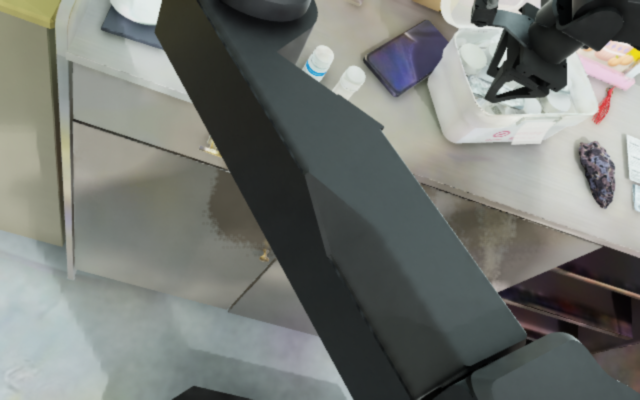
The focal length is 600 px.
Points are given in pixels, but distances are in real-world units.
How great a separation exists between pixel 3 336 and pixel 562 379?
1.458 m

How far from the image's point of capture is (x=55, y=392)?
1417mm

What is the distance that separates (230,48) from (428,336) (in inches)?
8.14

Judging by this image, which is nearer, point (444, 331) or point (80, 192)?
point (444, 331)

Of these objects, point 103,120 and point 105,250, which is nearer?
point 103,120

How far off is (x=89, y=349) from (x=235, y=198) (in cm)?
77.1

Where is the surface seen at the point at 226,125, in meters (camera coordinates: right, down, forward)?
(-0.060, -0.048, 0.382)

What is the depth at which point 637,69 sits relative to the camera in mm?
998

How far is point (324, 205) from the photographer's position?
0.319 metres

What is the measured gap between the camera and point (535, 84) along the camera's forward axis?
0.711 metres

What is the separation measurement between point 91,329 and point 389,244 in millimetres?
1367

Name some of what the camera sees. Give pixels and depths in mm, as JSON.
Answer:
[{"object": "black flat rectangular slab", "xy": [109, 24], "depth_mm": 719}, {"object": "cupboard drawer", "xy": [143, 104], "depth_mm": 770}, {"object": "dark phone", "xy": [386, 64], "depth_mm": 849}]

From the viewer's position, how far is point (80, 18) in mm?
707

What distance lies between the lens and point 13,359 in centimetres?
141.3

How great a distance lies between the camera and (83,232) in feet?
3.975

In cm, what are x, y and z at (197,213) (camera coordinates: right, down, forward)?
(-21.2, 2.3, 103.6)

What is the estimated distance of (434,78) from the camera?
85.1 centimetres

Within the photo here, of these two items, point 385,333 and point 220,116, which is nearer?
point 385,333
